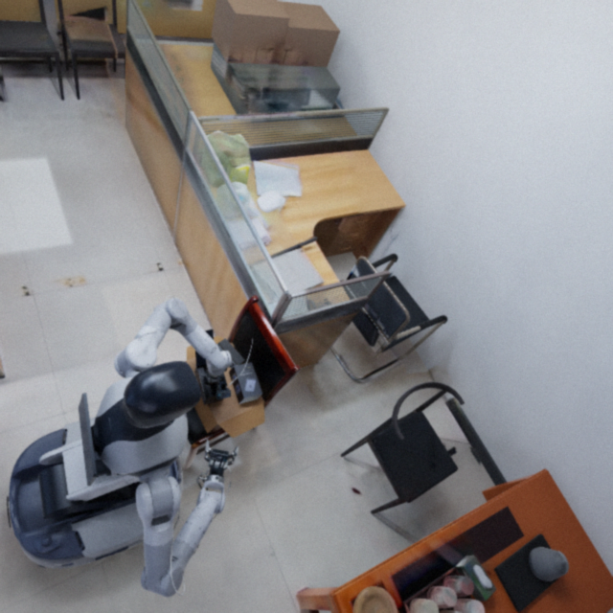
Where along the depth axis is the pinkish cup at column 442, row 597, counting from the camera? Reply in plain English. I'd estimate 1.97 m.
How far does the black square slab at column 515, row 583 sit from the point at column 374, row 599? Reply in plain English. I get 0.76 m.
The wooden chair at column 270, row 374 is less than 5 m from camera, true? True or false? true
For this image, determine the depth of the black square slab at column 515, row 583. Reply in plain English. Close to 2.20 m.
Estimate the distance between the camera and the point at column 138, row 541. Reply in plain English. Around 2.11 m.
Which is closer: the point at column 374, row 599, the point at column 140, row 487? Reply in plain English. The nearer one is the point at column 140, row 487.
